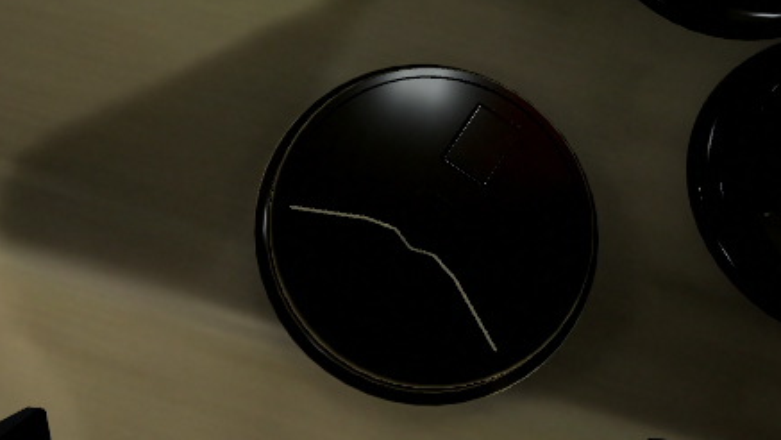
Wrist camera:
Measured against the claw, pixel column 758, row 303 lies right.
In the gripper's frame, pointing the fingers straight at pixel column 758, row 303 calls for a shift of 4.6 in right and 0.7 in down.
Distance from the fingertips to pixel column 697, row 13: 6.6 in.
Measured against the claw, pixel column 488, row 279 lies right.
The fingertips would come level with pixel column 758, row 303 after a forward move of 3.0 in.
